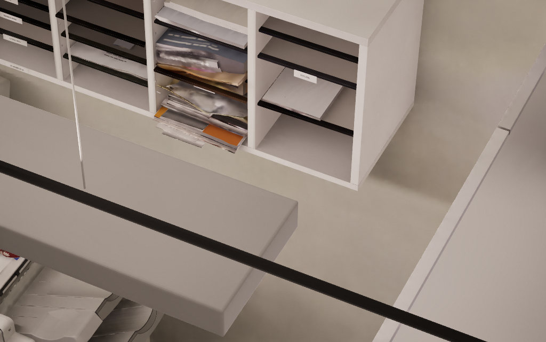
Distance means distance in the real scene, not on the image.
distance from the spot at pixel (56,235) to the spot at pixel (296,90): 1.5 m
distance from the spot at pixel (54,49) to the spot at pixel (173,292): 1.7 m
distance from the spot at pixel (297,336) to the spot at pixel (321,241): 0.4 m
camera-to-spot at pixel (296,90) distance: 3.2 m
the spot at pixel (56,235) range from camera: 1.8 m
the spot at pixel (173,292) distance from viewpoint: 1.8 m
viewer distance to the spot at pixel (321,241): 3.9 m
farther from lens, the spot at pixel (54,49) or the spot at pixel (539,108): The spot at pixel (54,49)
